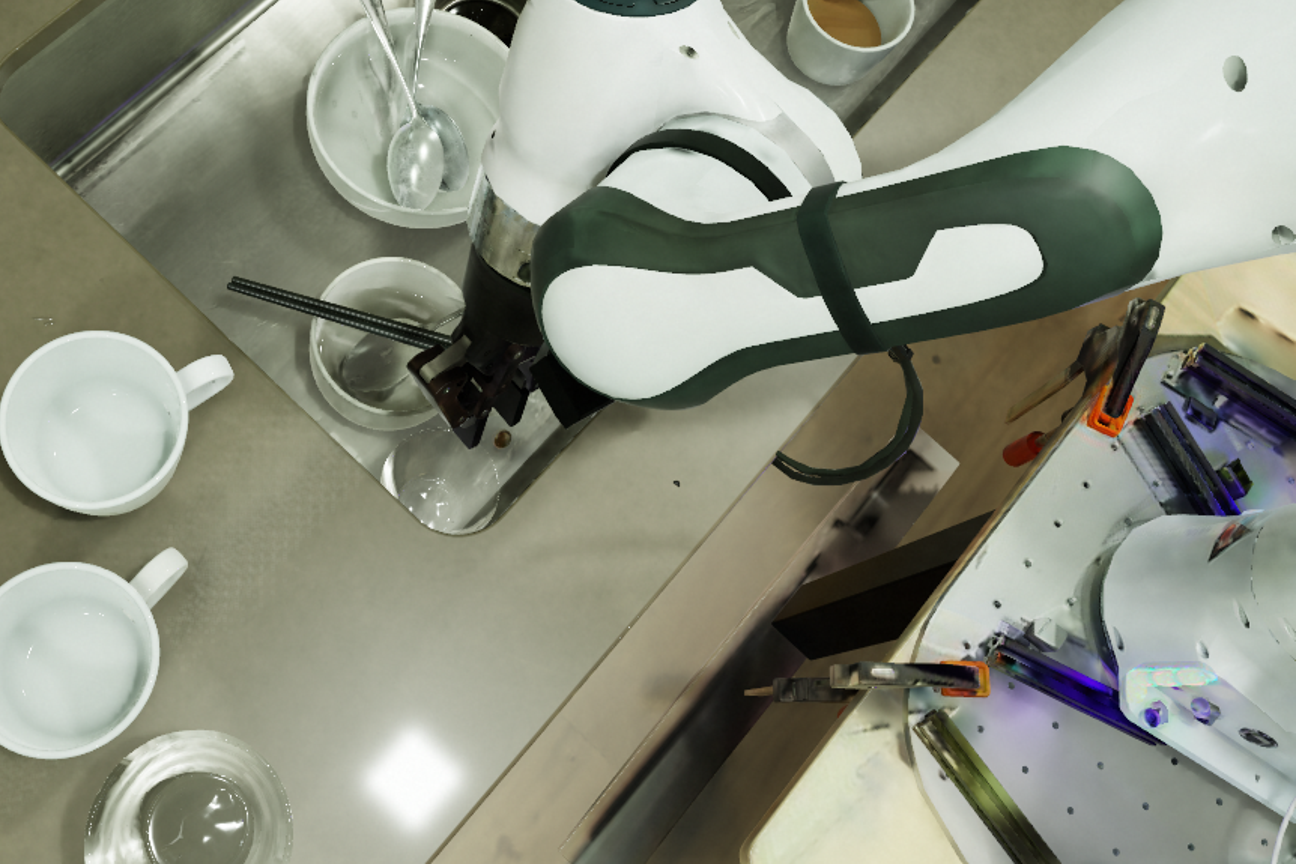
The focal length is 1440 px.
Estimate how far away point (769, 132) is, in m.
0.626
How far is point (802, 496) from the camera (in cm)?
180.6
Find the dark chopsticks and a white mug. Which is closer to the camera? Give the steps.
Dark chopsticks: pixel (271, 299), depth ≈ 92.3 cm
White mug: pixel (83, 407), depth ≈ 77.7 cm
Comparison: 77.7 < 92.3
Closer: white mug
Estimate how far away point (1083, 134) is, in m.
0.476
